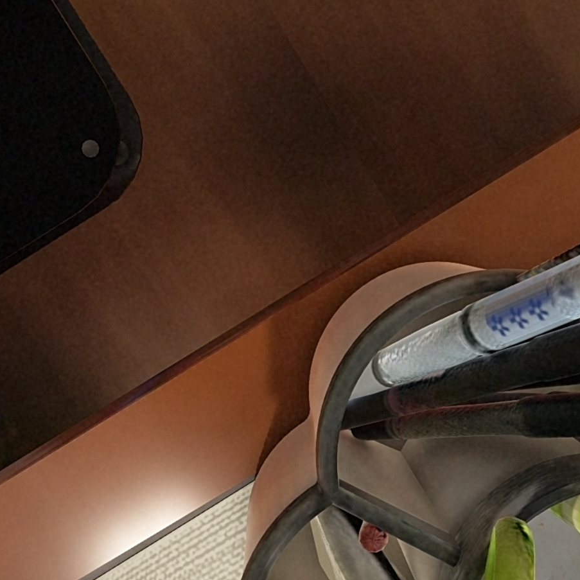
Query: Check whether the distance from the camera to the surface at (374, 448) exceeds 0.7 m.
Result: nope
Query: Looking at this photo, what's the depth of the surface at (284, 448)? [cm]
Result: 26.5 cm
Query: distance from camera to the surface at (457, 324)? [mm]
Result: 203 mm
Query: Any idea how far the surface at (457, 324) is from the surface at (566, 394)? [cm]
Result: 2.9 cm
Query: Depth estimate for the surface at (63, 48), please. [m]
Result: 0.633 m
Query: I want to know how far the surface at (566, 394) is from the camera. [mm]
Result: 187 mm
